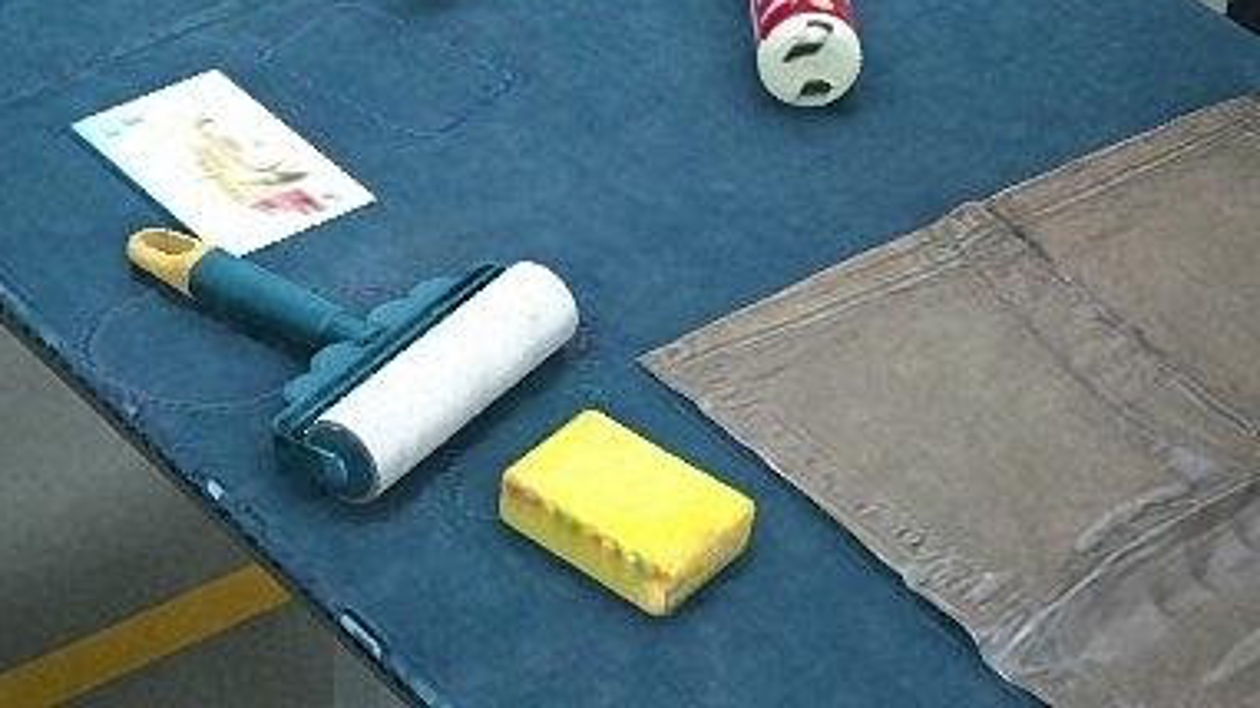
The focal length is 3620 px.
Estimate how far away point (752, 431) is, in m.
1.741
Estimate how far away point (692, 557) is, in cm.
163.5
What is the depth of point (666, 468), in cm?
168.3
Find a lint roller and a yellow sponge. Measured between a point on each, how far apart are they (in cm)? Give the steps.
Lint roller: pixel (454, 368), depth ≈ 171.5 cm
Yellow sponge: pixel (583, 501), depth ≈ 166.2 cm
Offset in the image plane ≈ 8.1 cm
Depth offset = 171.5 - 166.2 = 5.3 cm
Distance = sqrt(offset in the image plane^2 + depth offset^2) = sqrt(8.1^2 + 5.3^2) = 9.7 cm
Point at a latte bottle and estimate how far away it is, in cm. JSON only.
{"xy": [785, 11], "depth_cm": 195.9}
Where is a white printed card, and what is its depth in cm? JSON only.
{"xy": [213, 190], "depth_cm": 189.2}
